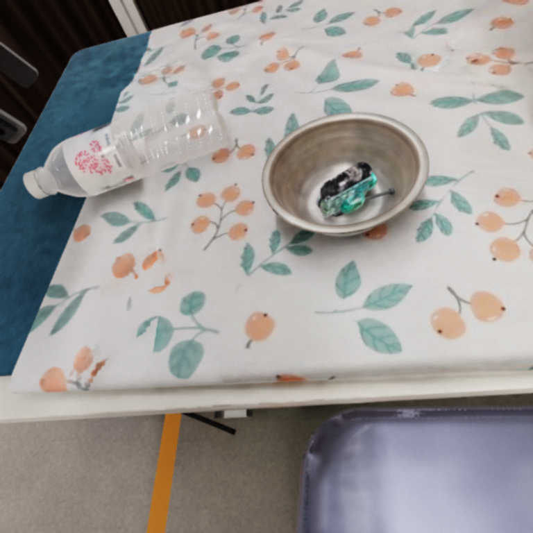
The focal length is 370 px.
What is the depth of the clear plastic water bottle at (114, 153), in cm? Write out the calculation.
Physical size: about 21.6 cm
Edges: (37, 183), (221, 114)
Size in the image = sqrt((221 - 37)^2 + (183 - 114)^2) = 197 px
Depth = focal length * physical size / size in the image = 370 * 21.6 / 197 = 40.6 cm
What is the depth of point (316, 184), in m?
0.362
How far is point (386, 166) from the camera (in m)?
0.339
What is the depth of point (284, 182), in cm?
34.0
